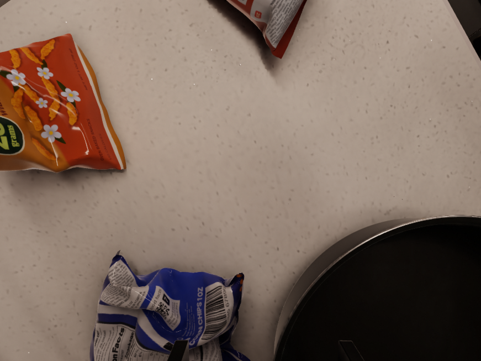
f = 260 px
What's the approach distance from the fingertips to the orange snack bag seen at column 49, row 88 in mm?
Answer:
Around 61 mm forward.
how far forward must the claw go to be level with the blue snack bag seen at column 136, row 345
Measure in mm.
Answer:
About 46 mm.
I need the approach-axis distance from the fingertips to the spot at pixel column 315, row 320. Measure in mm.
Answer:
Around 99 mm forward.
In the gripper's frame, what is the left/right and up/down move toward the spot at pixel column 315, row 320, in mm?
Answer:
To line the gripper up with the spot at pixel column 315, row 320 in its own frame, it should move 60 mm to the right and 45 mm down.
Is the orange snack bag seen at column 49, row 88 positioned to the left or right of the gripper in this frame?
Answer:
The answer is left.
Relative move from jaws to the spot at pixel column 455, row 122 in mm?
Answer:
189 mm to the right, 147 mm up and 106 mm forward in the hand's frame.
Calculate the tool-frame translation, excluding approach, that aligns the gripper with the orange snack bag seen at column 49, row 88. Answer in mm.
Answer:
In the gripper's own frame, pointing the fingers straight at the orange snack bag seen at column 49, row 88 calls for a shift of 160 mm to the left and 165 mm up.
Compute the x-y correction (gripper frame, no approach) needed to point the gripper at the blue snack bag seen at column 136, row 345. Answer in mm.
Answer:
Aligning the claw with the blue snack bag seen at column 136, row 345 in the gripper's own frame takes 94 mm to the left and 34 mm down.
